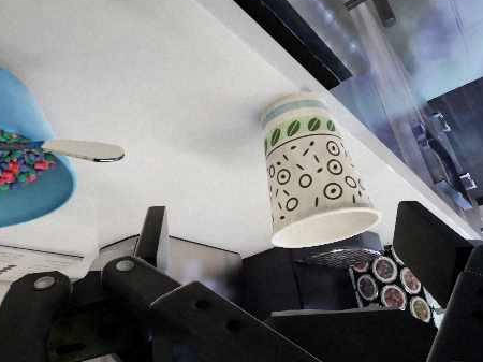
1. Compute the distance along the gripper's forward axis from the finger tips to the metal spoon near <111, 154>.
58 mm from the fingertips.
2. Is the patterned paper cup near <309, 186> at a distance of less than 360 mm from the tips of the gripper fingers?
yes
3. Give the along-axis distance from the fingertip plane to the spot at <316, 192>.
About 125 mm along the axis.
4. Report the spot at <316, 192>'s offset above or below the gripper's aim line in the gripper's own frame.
The up/down move of the end effector in its own frame that lines it up with the spot at <316, 192> is 45 mm down.
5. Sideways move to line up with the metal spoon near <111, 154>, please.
76 mm left, roughly.
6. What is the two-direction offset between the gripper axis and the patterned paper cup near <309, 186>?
Move the gripper 50 mm right and 42 mm down.
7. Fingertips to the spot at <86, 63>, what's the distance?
187 mm from the fingertips.
